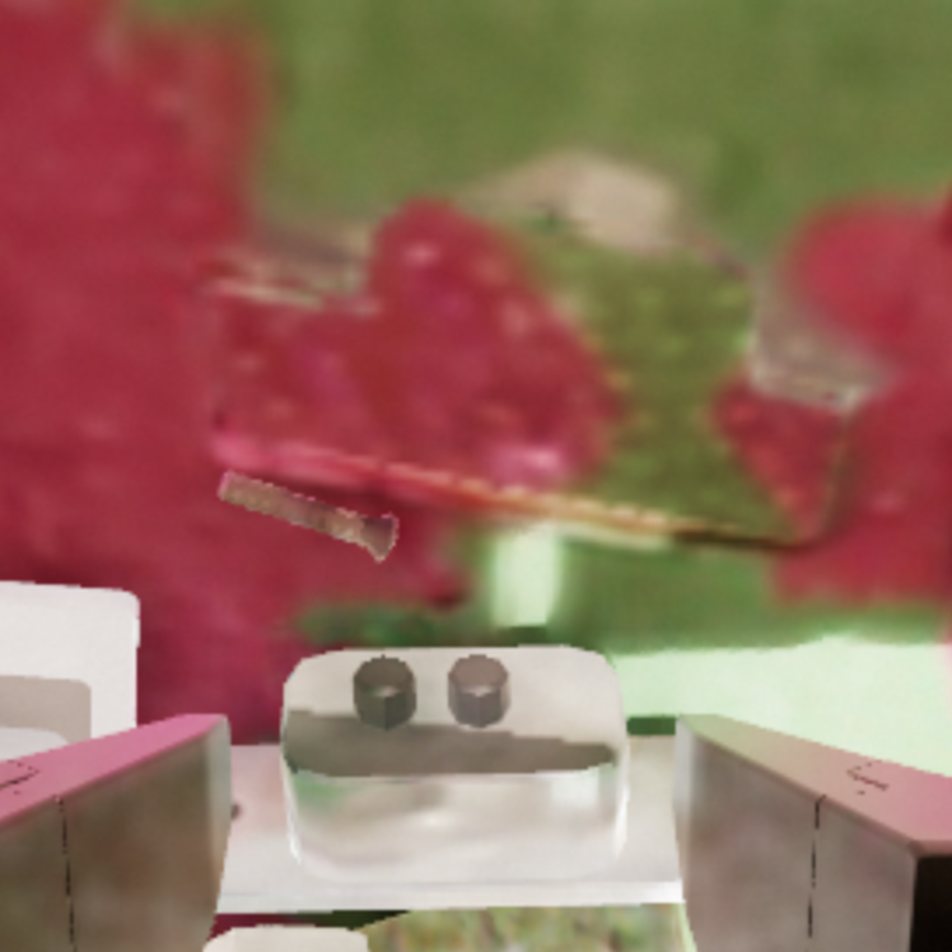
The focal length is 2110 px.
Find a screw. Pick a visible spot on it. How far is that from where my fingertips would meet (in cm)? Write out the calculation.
Where the fingertips would meet: at (452, 752), depth ~ 19.7 cm
Screw: at (253, 491), depth ~ 19.5 cm
Forward = object depth - fingertip depth = 19.5 - 19.7 = -0.2 cm
Right of the fingertips ~ -1.8 cm
Down from the fingertips ~ -2.4 cm
Total distance = sqrt(forward**2 + right**2 + down**2) = sqrt((-0.2)**2 + (-1.8)**2 + (-2.4)**2) = 3.0 cm
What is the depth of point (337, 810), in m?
0.20
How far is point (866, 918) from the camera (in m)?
0.13
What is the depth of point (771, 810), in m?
0.15
